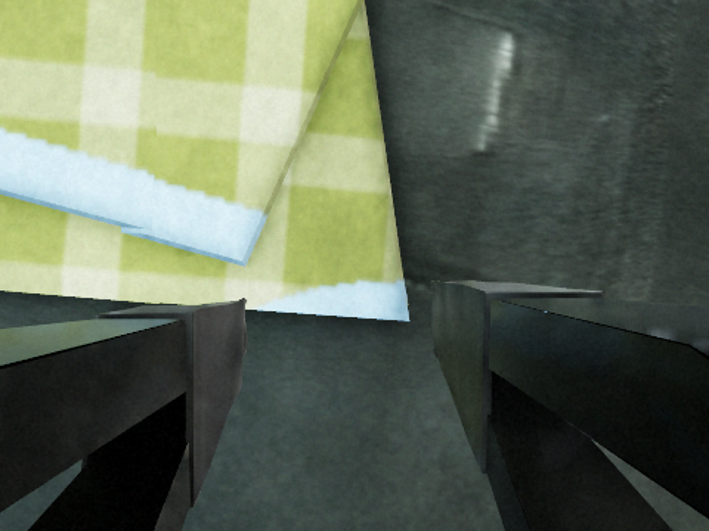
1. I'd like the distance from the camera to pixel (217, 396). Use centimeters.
10.0 cm
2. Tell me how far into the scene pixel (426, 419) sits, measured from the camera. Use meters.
0.198 m
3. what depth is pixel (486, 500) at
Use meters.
0.200 m
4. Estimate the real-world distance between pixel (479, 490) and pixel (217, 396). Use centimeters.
12.2 cm
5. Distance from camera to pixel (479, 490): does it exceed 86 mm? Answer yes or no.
Yes
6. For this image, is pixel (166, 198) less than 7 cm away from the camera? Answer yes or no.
No
